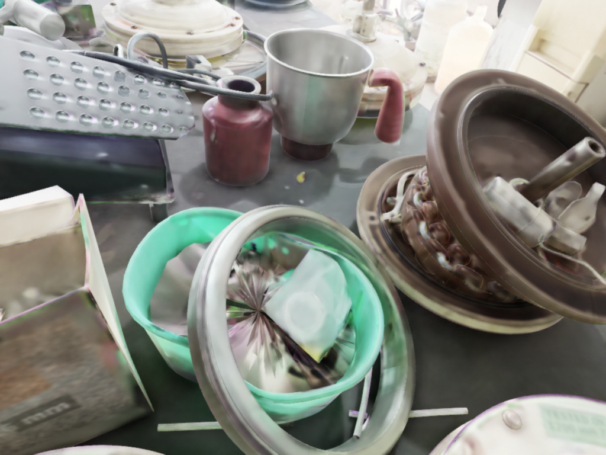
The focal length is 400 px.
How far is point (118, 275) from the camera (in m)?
0.303
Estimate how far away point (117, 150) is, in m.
0.289
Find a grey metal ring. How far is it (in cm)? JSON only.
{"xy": [397, 385], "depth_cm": 24.9}
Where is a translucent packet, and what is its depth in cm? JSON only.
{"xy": [324, 303], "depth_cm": 23.0}
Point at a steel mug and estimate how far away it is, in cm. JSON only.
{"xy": [306, 83], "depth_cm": 35.7}
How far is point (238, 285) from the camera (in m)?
0.265
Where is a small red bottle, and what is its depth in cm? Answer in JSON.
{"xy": [224, 124], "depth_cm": 35.0}
